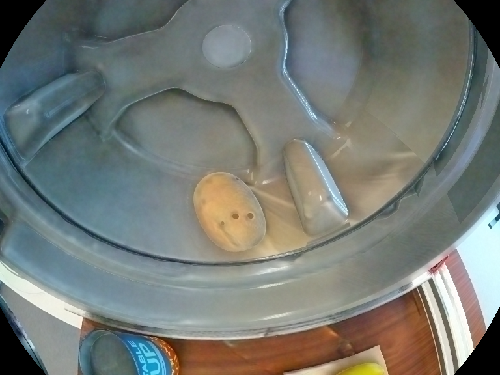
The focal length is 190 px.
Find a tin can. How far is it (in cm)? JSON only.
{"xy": [165, 361], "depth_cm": 11.0}
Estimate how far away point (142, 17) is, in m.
0.075
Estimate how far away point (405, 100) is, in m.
0.084
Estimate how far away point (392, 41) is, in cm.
7.6
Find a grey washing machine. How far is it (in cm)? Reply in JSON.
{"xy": [204, 294], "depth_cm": 11.2}
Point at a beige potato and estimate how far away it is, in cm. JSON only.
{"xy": [239, 210], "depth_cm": 10.8}
